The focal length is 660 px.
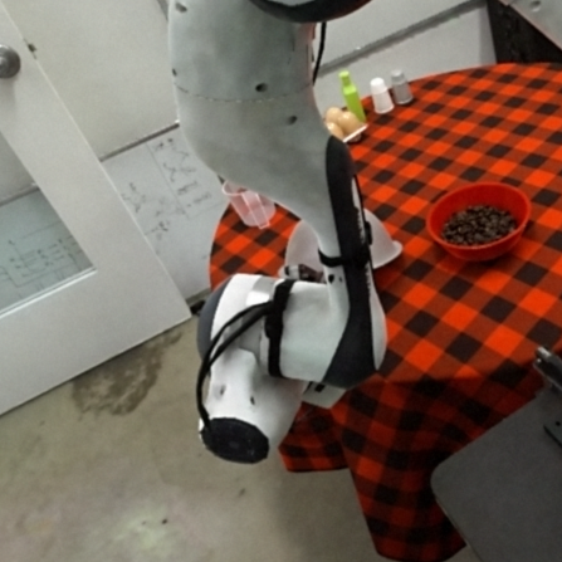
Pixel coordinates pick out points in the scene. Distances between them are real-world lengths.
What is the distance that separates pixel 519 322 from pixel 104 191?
1.480 metres

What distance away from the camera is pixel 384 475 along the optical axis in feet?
3.279

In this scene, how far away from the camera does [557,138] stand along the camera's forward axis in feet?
3.725

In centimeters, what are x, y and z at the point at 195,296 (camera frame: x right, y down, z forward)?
(-28.4, 4.4, 243.3)

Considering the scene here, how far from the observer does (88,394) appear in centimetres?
228.4

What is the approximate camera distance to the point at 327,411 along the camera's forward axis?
110.2 centimetres

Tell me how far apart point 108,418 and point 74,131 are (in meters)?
0.862

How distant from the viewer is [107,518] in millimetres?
1883

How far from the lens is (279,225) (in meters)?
1.249

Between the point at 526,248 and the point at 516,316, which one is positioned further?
the point at 526,248

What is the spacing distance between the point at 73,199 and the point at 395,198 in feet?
3.837

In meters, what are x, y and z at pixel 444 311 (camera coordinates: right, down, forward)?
(0.237, 0.043, 0.932)

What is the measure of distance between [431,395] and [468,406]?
51 millimetres

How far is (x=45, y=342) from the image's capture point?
7.429 feet

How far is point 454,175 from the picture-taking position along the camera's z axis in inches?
45.94

